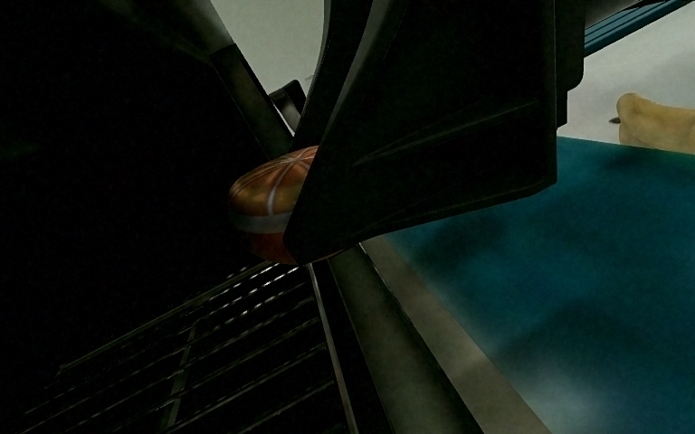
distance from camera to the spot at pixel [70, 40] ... 5.1 cm
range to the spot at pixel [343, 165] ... 7.8 cm
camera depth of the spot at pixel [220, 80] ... 15.0 cm
